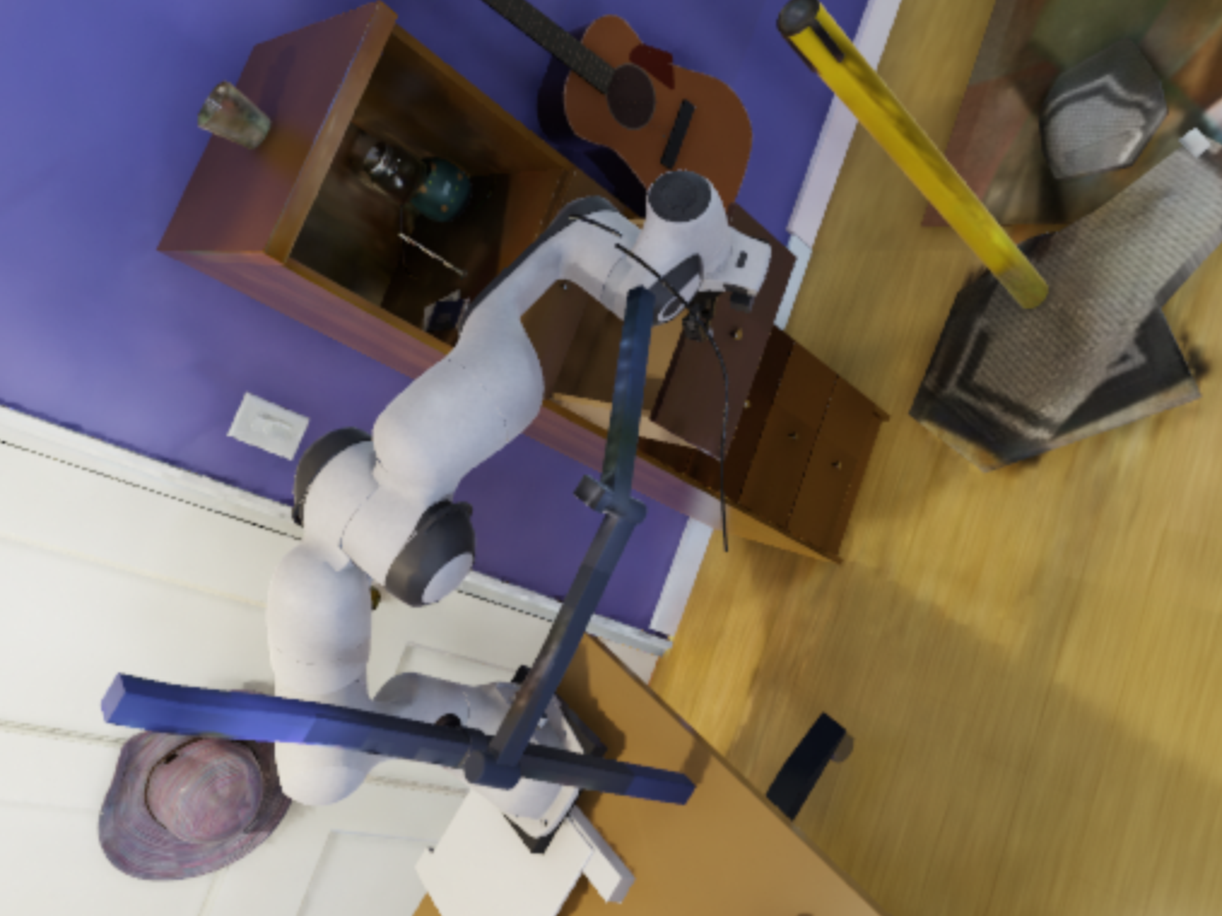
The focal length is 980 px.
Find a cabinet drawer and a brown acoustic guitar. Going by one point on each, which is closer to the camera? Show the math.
Cabinet drawer: at (827, 485), depth ≈ 211.8 cm
Brown acoustic guitar: at (603, 66), depth ≈ 191.1 cm
Comparison: 191.1 < 211.8
Closer to the camera: brown acoustic guitar
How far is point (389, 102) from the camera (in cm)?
155.4
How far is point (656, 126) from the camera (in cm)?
201.5
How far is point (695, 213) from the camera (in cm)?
106.3
